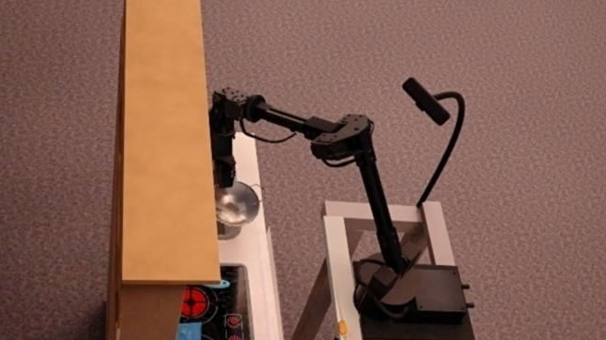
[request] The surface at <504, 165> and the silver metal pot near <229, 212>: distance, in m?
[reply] Approximately 1.48 m.
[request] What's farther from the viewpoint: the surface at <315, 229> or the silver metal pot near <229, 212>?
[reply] The surface at <315, 229>, it's more distant.
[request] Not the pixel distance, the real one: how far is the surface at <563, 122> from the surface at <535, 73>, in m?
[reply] Somewhere around 0.26 m.
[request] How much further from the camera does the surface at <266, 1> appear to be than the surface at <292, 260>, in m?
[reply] The surface at <266, 1> sits 0.75 m further back.
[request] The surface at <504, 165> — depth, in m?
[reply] I'd estimate 2.74 m.
